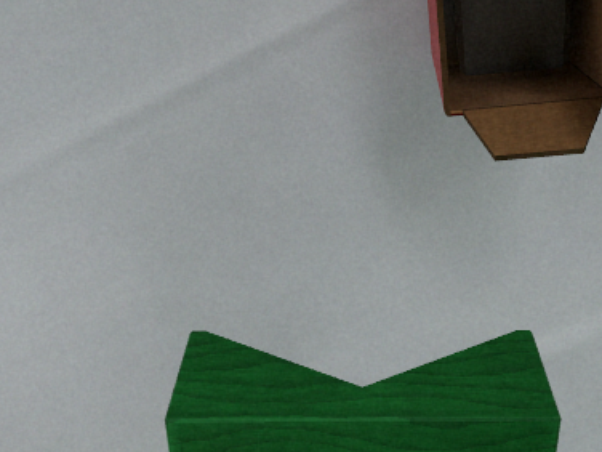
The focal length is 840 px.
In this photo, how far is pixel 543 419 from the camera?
0.184 metres

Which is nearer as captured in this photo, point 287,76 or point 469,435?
point 469,435

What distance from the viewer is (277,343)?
0.559 m

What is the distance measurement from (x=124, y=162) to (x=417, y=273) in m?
0.195

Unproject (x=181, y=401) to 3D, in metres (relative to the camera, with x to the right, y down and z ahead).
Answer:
(-0.027, 0.040, 0.193)

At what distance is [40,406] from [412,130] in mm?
320

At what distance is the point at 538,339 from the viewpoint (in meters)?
0.536

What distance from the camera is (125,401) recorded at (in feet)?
1.924

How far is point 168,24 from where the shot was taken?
19.56 inches

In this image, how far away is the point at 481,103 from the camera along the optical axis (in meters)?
0.338

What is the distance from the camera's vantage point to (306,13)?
48.5 cm

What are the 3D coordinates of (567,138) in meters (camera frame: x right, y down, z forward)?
(0.099, -0.032, 0.307)

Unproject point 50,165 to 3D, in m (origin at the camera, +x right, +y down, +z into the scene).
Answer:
(-0.155, -0.037, 0.534)

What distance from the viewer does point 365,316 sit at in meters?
0.545

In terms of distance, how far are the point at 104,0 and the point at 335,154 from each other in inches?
6.34

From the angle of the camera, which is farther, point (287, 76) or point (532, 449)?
point (287, 76)

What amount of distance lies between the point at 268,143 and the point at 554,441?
350 mm

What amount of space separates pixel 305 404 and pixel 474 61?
0.242 m

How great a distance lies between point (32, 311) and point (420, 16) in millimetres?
316

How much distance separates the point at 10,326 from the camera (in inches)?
22.71
